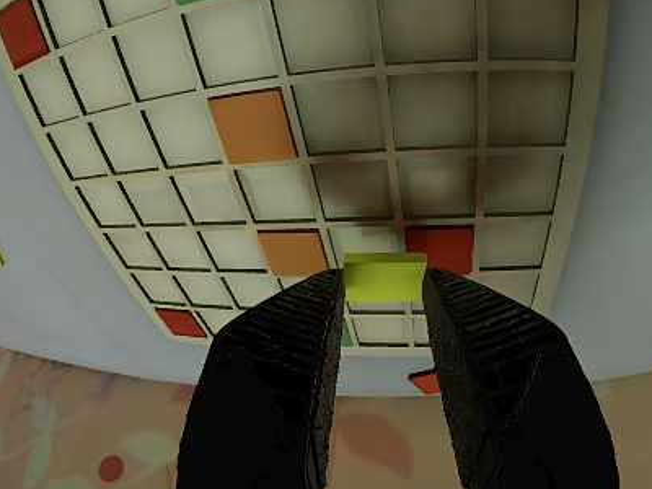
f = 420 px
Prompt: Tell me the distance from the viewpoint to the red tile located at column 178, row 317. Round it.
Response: roughly 0.23 m

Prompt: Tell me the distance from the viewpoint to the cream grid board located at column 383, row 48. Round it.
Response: roughly 0.11 m

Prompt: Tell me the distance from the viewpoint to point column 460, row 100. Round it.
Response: roughly 0.11 m

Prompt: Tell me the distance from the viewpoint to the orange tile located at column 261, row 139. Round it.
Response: roughly 0.13 m

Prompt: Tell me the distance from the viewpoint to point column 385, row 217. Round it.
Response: roughly 0.15 m

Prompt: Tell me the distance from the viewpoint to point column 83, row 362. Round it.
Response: roughly 0.35 m

